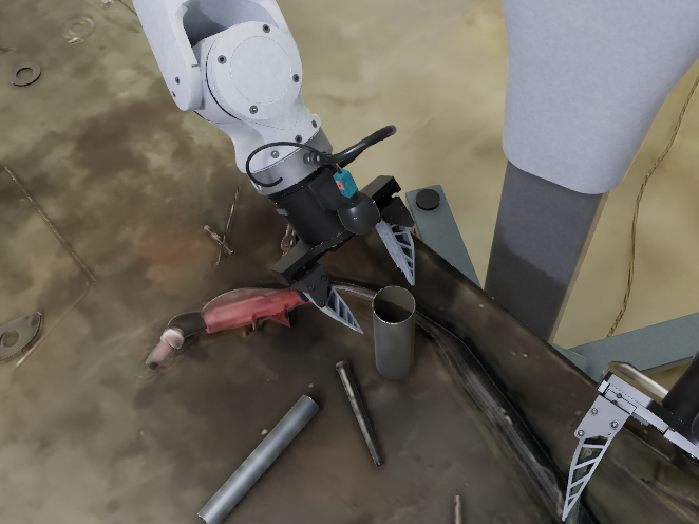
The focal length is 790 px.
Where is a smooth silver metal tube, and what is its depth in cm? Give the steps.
Position in the image: (241, 478)
Edges: (205, 521), (313, 400)
Size in pixels = sqrt((313 - 205)^2 + (521 - 400)^2) = 162 px
Physical size ≈ 15.7 cm
Depth = focal length * physical size / size in pixels = 790 * 15.7 / 162 = 76.6 cm
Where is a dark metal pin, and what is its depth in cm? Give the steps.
Position in the image: (361, 420)
Edges: (340, 361), (378, 465)
Size in pixels = sqrt((378 - 340)^2 + (465 - 361)^2) = 111 px
Physical size ≈ 11.7 cm
Depth = focal length * physical size / size in pixels = 790 * 11.7 / 111 = 83.3 cm
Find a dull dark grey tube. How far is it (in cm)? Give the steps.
Position in the image: (395, 309)
Edges: (374, 332), (414, 332)
Size in pixels = 414 - 374 = 40 px
Physical size ≈ 4.0 cm
Depth = focal length * physical size / size in pixels = 790 * 4.0 / 40 = 79.0 cm
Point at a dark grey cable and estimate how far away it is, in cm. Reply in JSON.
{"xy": [544, 466], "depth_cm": 75.6}
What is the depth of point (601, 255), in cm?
188.3
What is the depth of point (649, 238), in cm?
189.8
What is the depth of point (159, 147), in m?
1.043
